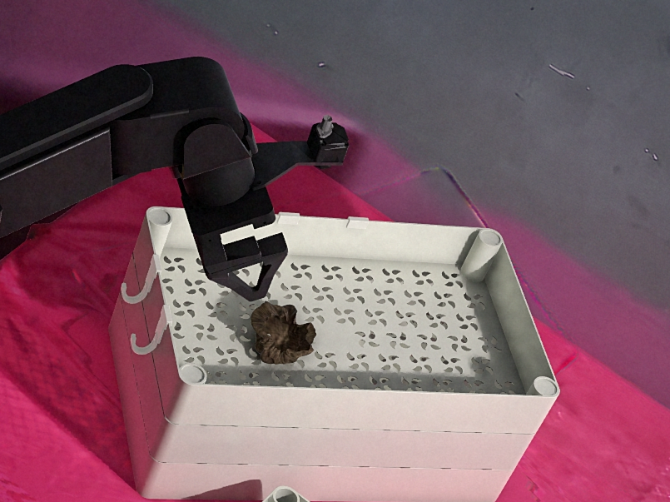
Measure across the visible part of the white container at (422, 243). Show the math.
True size ≈ 37.3 cm
Opposite edges: (144, 314), (535, 326)
Size in pixels = √((535 - 144)² + (326 - 314)²) = 391 px
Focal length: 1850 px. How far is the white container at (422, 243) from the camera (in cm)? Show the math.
Distance from the camera = focal length × true size / size in pixels = 1850 × 37.3 / 391 = 176.5 cm
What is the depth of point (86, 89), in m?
1.360
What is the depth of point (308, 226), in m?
1.727
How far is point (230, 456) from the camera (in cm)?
161.4
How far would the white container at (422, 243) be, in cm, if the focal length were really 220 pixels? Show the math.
Distance from the camera = focal length × true size / size in pixels = 220 × 37.3 / 391 = 21.0 cm
